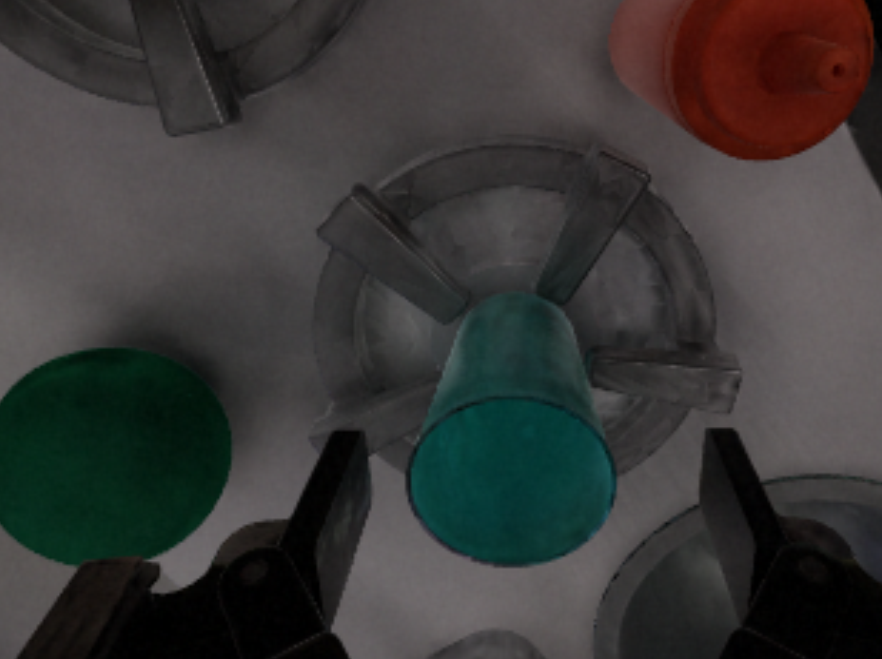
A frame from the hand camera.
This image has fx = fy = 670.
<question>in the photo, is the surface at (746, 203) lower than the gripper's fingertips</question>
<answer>No.</answer>
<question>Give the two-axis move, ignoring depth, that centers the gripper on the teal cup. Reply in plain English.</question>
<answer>You'd go 2 millimeters to the right and 23 millimeters down.</answer>
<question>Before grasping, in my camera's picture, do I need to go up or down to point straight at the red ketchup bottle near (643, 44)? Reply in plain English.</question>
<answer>Up, in its own frame.</answer>
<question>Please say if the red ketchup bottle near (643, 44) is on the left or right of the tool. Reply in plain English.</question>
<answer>For the red ketchup bottle near (643, 44), it's right.</answer>
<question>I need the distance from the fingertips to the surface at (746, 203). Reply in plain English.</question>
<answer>approx 103 millimeters</answer>
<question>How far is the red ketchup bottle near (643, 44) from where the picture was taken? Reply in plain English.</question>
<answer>Depth: 140 millimeters.</answer>
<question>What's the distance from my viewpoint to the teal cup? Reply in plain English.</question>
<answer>The depth is 200 millimeters.</answer>
